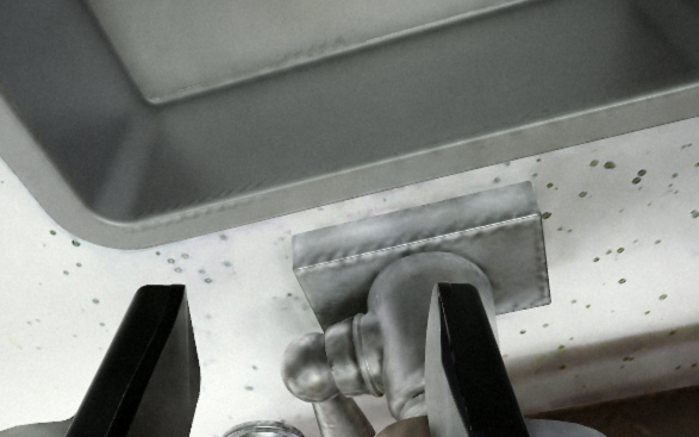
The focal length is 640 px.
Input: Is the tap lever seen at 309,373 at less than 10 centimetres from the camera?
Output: no
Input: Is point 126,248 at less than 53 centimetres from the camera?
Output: yes
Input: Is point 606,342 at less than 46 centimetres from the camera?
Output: yes
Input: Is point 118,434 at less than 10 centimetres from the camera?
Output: yes
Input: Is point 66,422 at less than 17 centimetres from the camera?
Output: yes
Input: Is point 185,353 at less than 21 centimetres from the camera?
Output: yes
